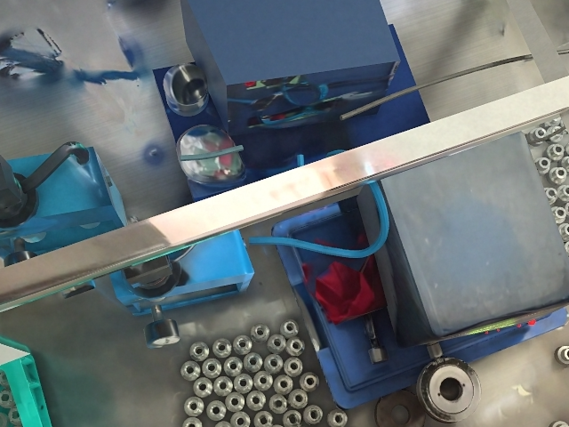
Q1. how far away is the red rag located at column 340, row 298 from the camera in this shot
In inches, please.
A1. 40.1 inches.

Q2. How much distance separates the camera from the blue hose located at column 318, row 248 (inches)?
A2. 37.6 inches.

Q3. Compute the depth of the steel ring located at column 438, row 386 in camera coordinates. In inches, please.
A3. 39.4 inches.

Q4. In this picture, how far from the camera is the thin grey strip located at column 496, row 63 (inches)?
A4. 41.6 inches.

Q5. What distance separates the bushing located at column 295, row 403 from the camera (inches)?
A5. 41.8 inches.

